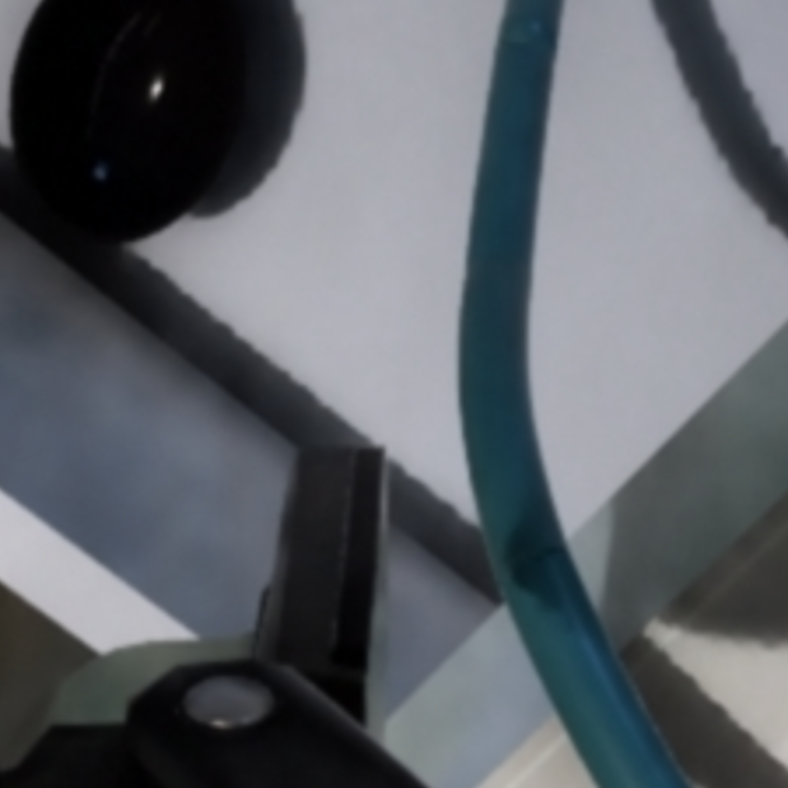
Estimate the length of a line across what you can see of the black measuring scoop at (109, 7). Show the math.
Physical span ≈ 3.1 cm
Edge pixels: (38, 7), (233, 7)
Span in pixels = 233 - 38 = 195 px
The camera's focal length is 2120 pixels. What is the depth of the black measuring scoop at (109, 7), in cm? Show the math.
Depth = focal length * physical span / span in pixels = 2120 * 3.1 / 195 = 33.7 cm
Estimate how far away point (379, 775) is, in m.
0.11
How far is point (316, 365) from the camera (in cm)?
39.3
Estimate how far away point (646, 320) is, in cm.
38.8
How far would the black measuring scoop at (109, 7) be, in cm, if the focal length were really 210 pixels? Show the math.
Depth = focal length * physical span / span in pixels = 210 * 3.1 / 195 = 3.3 cm
